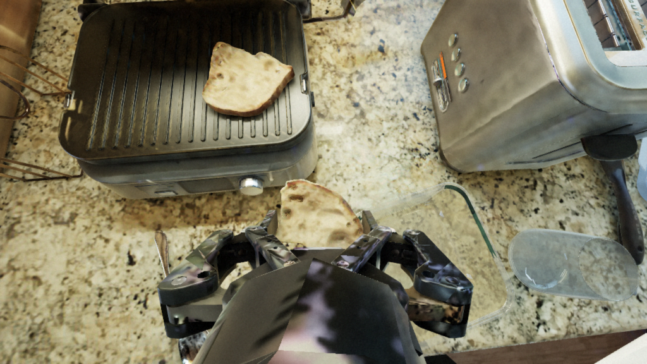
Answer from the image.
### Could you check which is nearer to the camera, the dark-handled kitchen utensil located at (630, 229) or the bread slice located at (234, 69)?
The bread slice.

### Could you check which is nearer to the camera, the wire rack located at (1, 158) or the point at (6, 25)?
The wire rack located at (1, 158).

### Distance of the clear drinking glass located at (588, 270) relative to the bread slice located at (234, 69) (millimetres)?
Around 515 mm.

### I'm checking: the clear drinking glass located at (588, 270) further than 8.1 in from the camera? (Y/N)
Y

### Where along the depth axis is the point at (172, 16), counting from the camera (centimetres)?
Maybe 29.8 cm.

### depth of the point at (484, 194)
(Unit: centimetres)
Maybe 34.5 cm.

